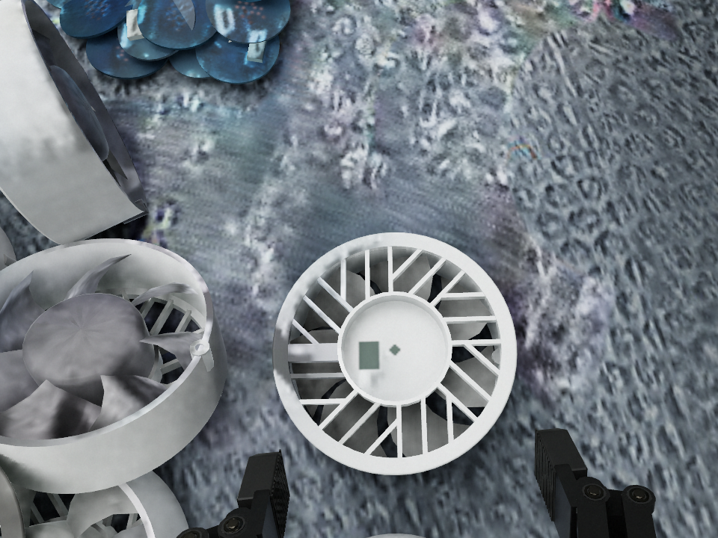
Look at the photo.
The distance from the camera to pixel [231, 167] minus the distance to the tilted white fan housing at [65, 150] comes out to 6.3 centimetres.
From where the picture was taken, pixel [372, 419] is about 20.4 centimetres away.
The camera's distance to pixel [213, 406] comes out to 19.4 centimetres.
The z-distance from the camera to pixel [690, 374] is 20.6 centimetres.
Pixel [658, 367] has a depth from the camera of 20.8 centimetres.
